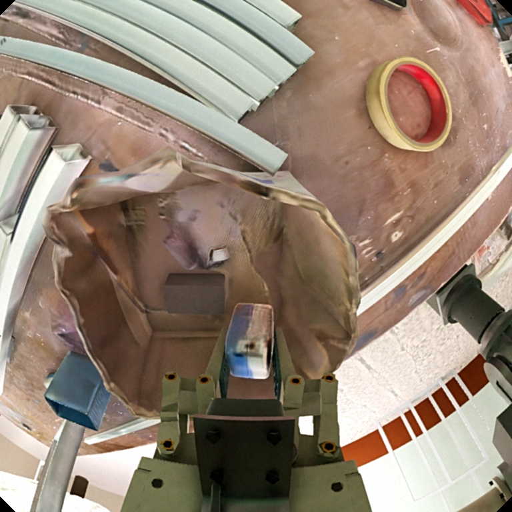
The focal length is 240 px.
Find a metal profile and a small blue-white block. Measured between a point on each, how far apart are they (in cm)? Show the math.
Metal profile: pixel (250, 153), depth ≈ 15.1 cm
Small blue-white block: pixel (242, 344), depth ≈ 13.6 cm
Gap in the image plane ≈ 12.0 cm
Depth gap = 15.1 − 13.6 = 1.5 cm
Straight-line distance = √(gap in the image plane² + depth gap²) = √(12.0² + 1.5²) = 12.1 cm
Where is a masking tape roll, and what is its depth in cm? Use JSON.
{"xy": [437, 123], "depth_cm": 17.0}
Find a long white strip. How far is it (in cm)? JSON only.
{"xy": [371, 299], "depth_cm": 25.0}
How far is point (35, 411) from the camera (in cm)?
37.9
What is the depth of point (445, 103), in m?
0.15
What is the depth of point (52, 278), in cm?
21.9
